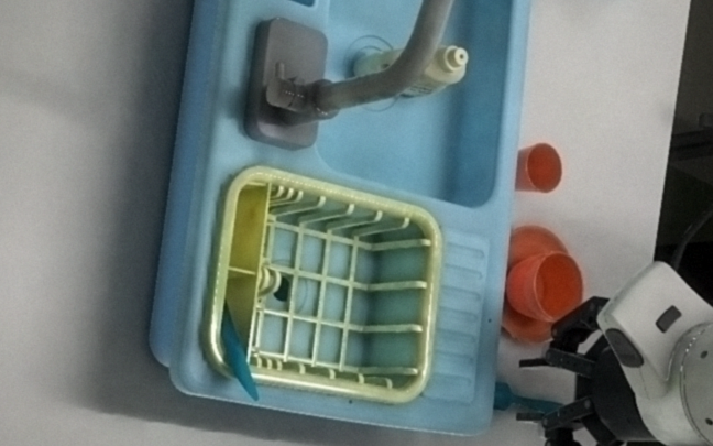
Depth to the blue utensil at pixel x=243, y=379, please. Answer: 36.3 inches
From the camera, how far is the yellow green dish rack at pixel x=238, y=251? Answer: 38.6 inches
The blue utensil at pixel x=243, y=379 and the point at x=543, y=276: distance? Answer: 15.7 inches
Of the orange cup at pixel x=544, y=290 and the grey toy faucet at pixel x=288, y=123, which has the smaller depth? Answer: the grey toy faucet
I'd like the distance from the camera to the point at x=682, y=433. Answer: 37.7 inches
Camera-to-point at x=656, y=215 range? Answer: 53.1 inches
